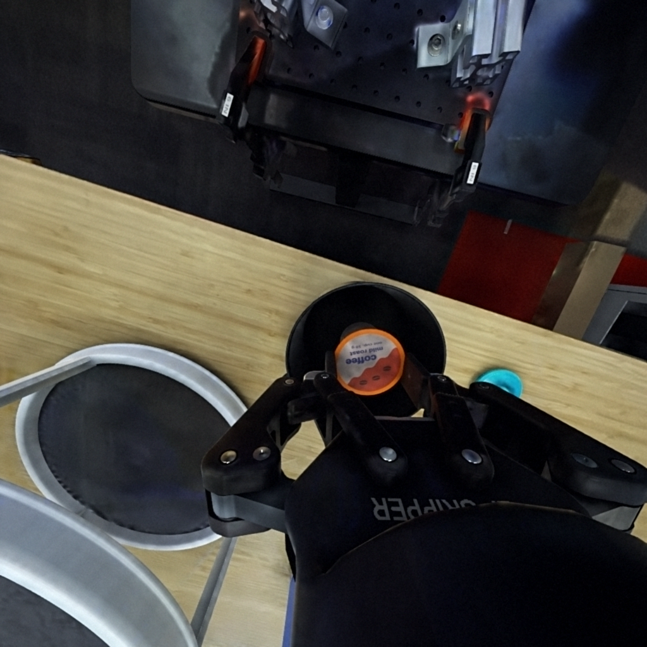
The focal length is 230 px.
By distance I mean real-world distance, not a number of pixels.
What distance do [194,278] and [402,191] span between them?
0.974 m

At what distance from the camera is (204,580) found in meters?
0.385

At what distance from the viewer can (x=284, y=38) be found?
25.0 centimetres

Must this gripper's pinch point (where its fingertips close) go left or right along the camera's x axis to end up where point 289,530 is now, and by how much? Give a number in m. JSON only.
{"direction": "left", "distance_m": 0.041}

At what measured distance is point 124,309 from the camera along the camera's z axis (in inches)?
10.56

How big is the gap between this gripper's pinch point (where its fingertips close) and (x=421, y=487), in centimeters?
10.7

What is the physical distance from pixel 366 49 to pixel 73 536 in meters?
0.470

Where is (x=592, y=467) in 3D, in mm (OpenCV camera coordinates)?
(83, 44, 71)

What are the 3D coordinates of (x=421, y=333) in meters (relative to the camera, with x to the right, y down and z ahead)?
(0.091, 0.009, 0.215)

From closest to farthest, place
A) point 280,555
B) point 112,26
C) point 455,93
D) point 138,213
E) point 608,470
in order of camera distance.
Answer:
1. point 608,470
2. point 138,213
3. point 455,93
4. point 280,555
5. point 112,26

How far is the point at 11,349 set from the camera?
0.936 feet

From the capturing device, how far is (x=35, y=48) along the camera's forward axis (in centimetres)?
87.1

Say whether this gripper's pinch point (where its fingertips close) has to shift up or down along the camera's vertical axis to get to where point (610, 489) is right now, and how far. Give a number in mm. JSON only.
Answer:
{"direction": "down", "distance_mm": 20}

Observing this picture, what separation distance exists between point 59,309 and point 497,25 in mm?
549

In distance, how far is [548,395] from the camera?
0.281 m

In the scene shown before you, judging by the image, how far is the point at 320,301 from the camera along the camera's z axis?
0.245 meters

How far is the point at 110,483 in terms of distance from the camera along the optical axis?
310 mm

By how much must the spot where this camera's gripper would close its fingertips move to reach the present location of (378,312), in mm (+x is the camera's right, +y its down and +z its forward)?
(29, -41, 84)

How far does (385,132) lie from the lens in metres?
0.285

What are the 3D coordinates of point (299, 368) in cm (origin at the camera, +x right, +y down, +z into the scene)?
(-2.2, 4.3, 21.7)

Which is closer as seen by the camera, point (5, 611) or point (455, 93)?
point (5, 611)

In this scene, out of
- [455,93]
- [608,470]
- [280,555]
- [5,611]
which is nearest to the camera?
[608,470]

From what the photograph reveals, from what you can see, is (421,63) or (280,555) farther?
(280,555)

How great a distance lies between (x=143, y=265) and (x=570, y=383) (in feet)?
1.685

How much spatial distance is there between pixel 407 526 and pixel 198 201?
4.057 ft

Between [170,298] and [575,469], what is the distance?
325mm

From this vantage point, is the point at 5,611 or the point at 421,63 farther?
the point at 421,63
